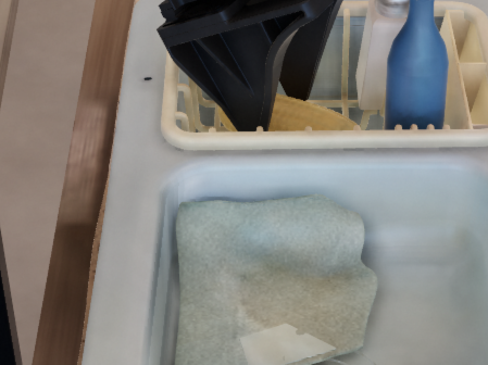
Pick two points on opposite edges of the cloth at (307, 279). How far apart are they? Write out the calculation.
True span ≈ 10.0 cm
Edges: (179, 279), (377, 279)
Apparent span = 377 − 179 = 198 px
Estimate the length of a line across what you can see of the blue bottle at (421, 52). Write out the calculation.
True span ≈ 3.0 cm
Edges: (389, 51), (447, 54)
Apparent span = √((447 − 389)² + (54 − 51)²) = 58 px
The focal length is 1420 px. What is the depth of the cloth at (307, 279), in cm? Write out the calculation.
Depth = focal length × true span / apparent span = 1420 × 10.0 / 198 = 71.7 cm
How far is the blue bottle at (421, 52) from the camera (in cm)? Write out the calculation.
Depth = focal length × true span / apparent span = 1420 × 3.0 / 58 = 73.4 cm
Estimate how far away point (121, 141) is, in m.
0.74
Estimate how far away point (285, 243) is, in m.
0.73
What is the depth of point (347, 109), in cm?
83.1
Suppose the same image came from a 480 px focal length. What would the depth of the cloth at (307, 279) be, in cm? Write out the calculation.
Depth = focal length × true span / apparent span = 480 × 10.0 / 198 = 24.2 cm
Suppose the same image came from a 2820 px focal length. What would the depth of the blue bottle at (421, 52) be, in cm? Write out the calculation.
Depth = focal length × true span / apparent span = 2820 × 3.0 / 58 = 145.9 cm
